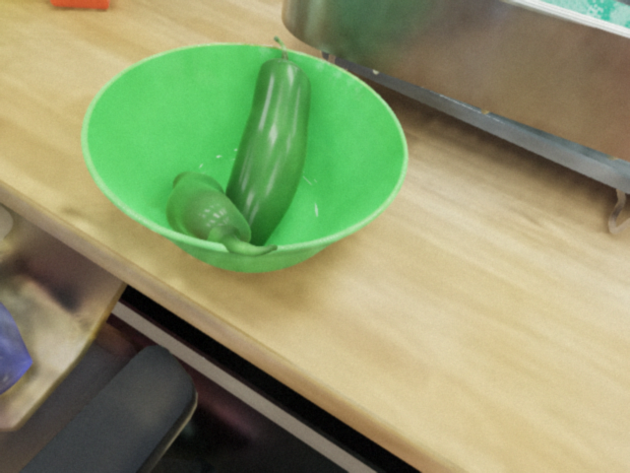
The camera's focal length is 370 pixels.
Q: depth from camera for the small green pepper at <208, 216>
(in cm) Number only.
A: 13.9
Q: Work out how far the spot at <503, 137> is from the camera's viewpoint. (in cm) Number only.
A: 27.8
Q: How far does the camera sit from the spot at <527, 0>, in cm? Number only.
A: 20.3
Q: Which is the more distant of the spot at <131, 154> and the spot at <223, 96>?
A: spot at <223, 96>
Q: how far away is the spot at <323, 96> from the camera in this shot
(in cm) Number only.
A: 24.0
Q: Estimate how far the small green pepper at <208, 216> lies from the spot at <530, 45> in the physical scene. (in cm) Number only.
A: 21.2
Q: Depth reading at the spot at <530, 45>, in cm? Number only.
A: 21.6
